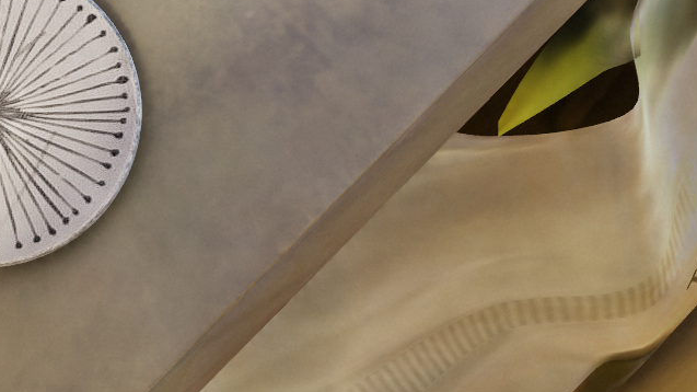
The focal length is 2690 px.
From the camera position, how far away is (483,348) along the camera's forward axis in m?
1.515

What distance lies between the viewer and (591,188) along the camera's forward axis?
126.2 centimetres

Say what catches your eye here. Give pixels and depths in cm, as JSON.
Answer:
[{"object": "white coaster", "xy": [28, 149], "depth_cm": 90.3}]

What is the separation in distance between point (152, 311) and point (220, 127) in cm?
6.6

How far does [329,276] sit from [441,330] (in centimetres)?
16.7

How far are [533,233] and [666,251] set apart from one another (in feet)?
0.460

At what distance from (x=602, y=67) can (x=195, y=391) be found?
12.08 inches

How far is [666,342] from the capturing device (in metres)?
1.643

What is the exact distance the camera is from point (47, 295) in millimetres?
902

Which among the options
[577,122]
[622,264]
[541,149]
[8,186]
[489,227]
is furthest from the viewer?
[577,122]

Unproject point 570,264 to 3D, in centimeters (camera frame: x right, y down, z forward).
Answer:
(11.4, 3.5, 137.9)

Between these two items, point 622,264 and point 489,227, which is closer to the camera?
point 489,227

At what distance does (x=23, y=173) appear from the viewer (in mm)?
901

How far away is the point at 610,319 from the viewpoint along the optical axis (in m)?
1.499

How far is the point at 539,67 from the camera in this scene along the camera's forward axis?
1171 millimetres

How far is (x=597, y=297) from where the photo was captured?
143.6 centimetres

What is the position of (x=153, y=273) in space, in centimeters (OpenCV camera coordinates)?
(-6.5, 2.6, 90.1)

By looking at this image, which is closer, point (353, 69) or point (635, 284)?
point (353, 69)
